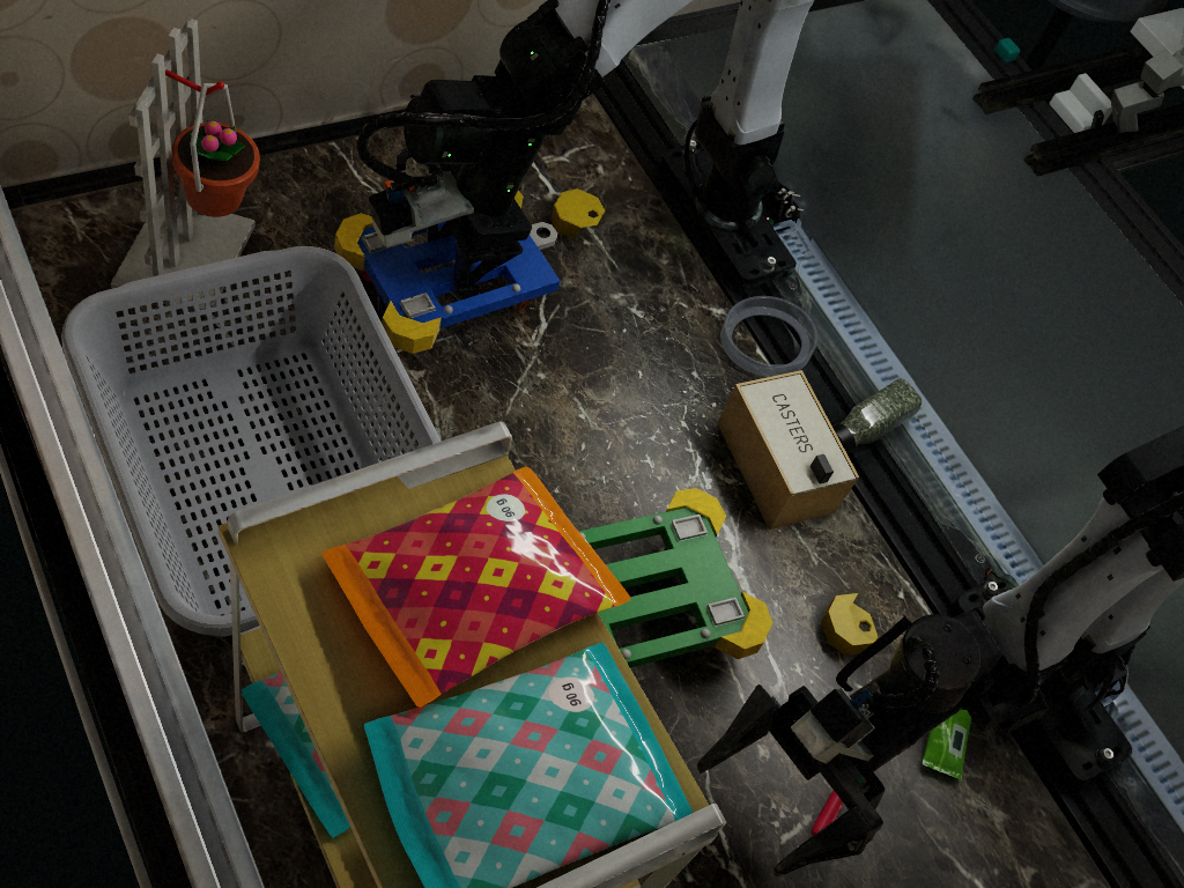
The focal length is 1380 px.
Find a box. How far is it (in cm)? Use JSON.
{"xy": [809, 475], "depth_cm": 131.6}
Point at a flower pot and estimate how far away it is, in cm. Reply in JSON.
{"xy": [217, 182], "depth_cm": 124.9}
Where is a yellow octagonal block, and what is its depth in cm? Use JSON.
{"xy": [576, 212], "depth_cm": 150.7}
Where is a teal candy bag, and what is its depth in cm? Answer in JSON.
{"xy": [577, 734], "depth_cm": 81.4}
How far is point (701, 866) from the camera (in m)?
1.156
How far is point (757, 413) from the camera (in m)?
1.345
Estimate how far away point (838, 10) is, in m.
1.823
